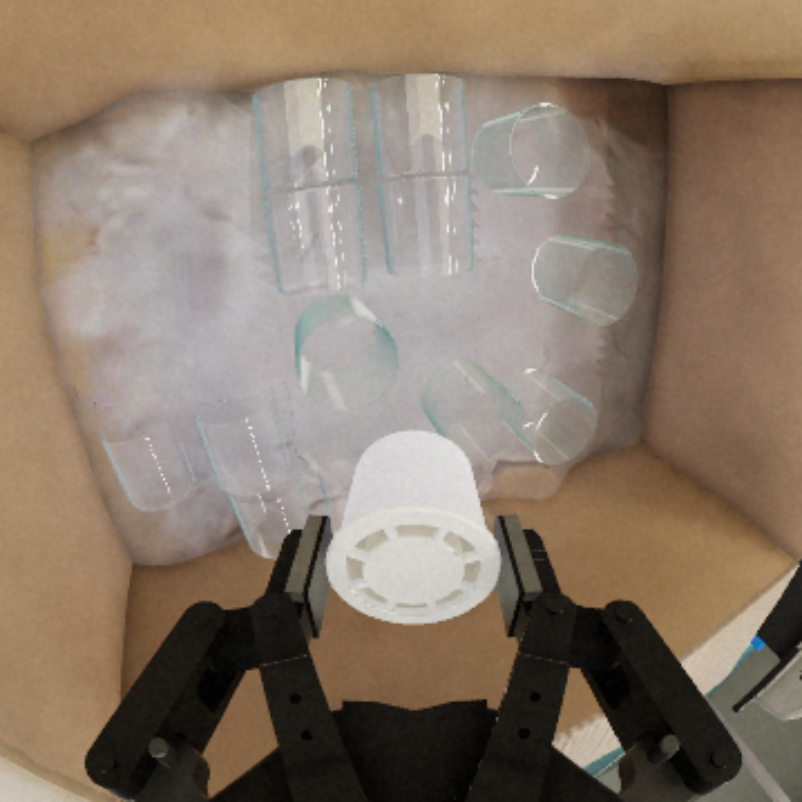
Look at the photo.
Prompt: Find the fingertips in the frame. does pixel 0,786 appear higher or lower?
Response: lower

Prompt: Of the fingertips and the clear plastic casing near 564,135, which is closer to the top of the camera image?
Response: the clear plastic casing near 564,135

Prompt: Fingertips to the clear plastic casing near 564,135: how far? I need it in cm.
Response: 24.3

